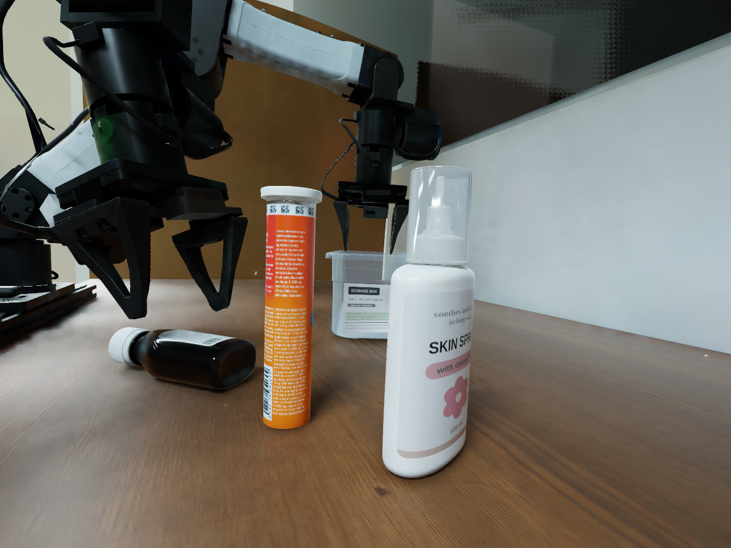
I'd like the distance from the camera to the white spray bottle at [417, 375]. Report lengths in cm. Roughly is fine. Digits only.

17

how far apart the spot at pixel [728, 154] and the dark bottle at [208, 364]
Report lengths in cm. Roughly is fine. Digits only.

60

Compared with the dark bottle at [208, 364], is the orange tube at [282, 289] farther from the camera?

no

